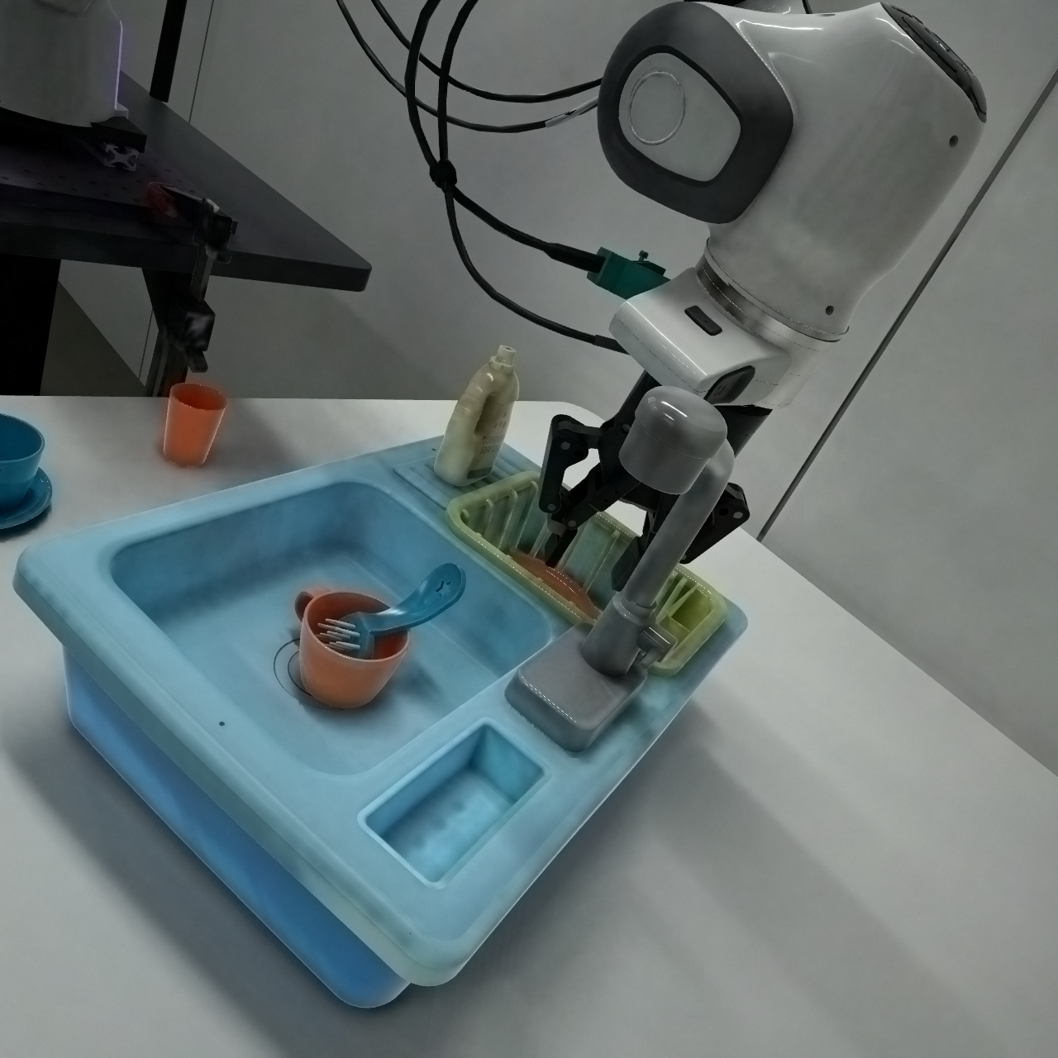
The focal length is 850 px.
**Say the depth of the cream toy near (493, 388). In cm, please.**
56.3

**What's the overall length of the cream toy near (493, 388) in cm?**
10.0

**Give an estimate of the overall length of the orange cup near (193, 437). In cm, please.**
6.3

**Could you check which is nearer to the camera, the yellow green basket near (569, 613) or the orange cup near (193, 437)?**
yellow green basket

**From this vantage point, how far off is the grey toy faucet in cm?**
29.4

